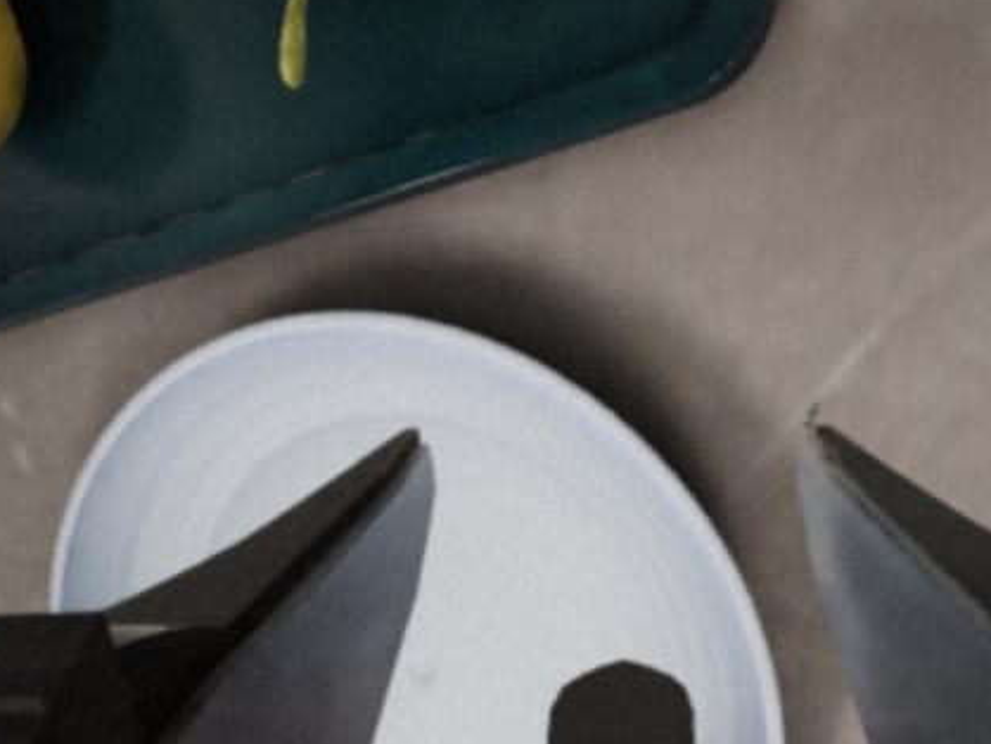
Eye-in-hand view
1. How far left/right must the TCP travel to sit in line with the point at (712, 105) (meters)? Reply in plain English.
For the fingers to line up with the point at (712, 105), the hand should shift 0.022 m right.
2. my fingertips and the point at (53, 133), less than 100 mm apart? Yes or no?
no
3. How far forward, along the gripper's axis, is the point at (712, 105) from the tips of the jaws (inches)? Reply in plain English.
Measured along the approach axis, the fingertips are short of the point at (712, 105) by 3.7 in.
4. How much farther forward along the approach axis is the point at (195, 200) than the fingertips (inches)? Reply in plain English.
The gripper's remaining advance to be level with the point at (195, 200) is 4.7 in.
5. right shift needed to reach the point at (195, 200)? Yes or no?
no
